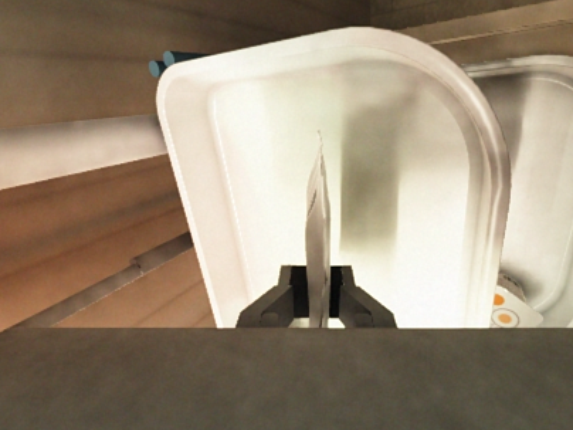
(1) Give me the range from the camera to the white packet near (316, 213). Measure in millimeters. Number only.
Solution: 100
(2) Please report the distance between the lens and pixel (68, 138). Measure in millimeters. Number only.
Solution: 208
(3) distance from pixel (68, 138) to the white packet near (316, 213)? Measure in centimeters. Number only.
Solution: 18.8
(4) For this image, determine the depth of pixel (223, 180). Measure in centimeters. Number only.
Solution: 29.2
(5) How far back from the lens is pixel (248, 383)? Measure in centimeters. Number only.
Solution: 7.2
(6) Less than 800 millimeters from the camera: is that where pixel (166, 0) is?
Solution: Yes
